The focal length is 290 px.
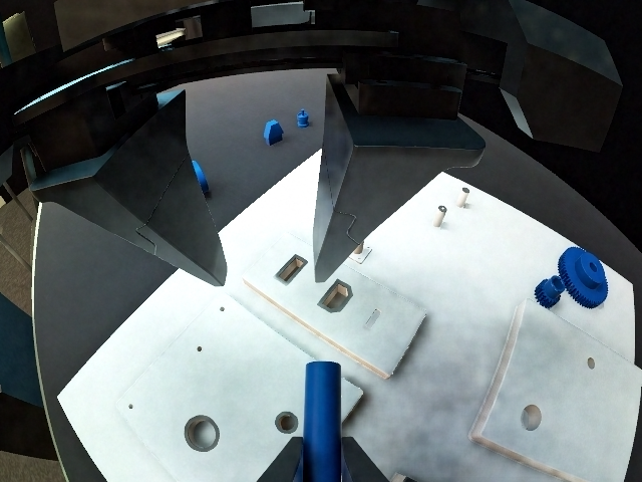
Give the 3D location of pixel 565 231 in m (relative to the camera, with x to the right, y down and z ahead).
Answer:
(0.264, -0.010, 0.238)

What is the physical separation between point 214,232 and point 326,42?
0.080 metres

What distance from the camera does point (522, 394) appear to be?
0.430 ft

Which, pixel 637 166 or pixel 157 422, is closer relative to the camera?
pixel 157 422

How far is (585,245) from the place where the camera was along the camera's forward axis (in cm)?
22.6

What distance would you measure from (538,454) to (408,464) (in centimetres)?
8.1

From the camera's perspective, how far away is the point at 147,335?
0.172 m

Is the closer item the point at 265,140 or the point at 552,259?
the point at 552,259

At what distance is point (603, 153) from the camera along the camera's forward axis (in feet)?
1.379

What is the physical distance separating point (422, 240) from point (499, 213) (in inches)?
3.75

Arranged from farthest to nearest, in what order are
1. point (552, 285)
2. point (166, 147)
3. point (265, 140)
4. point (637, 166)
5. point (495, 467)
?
point (637, 166) → point (265, 140) → point (552, 285) → point (495, 467) → point (166, 147)

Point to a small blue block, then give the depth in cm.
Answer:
(273, 129), 30.5 cm

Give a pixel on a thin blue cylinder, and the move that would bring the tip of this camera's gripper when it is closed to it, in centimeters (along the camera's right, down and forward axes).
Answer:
(318, 400), offset (0.0, -1.9, 0.4)

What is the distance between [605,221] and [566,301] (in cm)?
19.1

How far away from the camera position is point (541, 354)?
145 mm

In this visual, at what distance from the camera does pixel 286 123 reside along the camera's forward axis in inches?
13.89

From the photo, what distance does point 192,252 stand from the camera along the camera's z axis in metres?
0.086

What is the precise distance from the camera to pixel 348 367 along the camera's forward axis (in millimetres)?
163

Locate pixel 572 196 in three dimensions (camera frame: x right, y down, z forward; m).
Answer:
(0.324, -0.058, 0.276)
